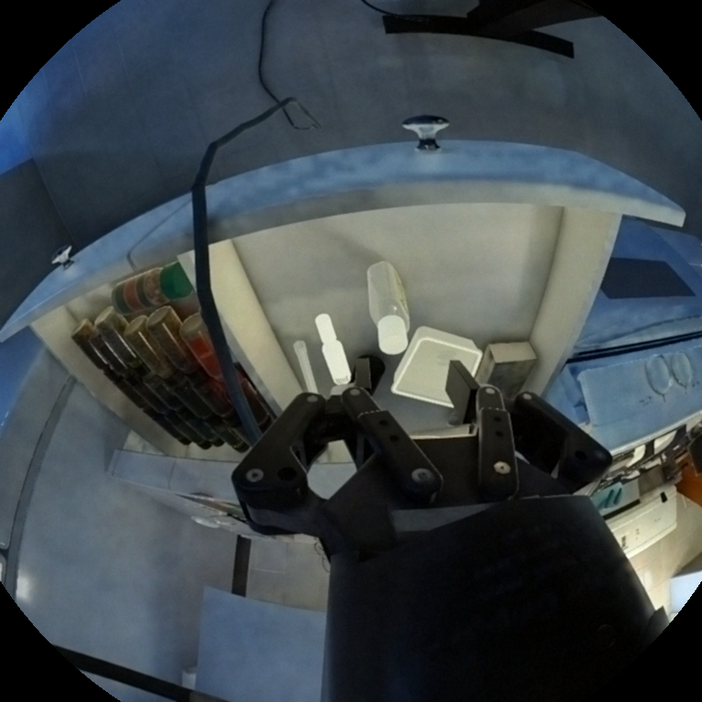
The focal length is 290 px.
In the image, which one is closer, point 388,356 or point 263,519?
point 263,519

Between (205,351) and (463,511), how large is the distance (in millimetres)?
328

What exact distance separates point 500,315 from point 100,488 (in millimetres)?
716

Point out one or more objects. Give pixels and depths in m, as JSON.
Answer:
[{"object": "white bottle", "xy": [342, 372], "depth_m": 0.361}]

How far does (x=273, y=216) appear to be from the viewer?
0.12m

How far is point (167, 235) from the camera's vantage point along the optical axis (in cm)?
13.0

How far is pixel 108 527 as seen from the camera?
0.33m

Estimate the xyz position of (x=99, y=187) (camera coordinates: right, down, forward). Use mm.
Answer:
(-1060, -687, 746)

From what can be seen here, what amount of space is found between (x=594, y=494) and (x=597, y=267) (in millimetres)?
718

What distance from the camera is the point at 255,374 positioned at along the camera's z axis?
299 mm

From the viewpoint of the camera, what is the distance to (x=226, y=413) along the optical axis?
0.42 m

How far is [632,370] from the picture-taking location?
0.27 metres

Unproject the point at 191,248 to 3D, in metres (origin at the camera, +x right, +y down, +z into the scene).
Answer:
(-0.087, -0.056, 0.134)

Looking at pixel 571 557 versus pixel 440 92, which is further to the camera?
pixel 440 92

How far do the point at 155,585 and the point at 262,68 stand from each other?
1397 mm

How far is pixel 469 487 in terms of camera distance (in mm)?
75

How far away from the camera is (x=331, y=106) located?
66.1 cm
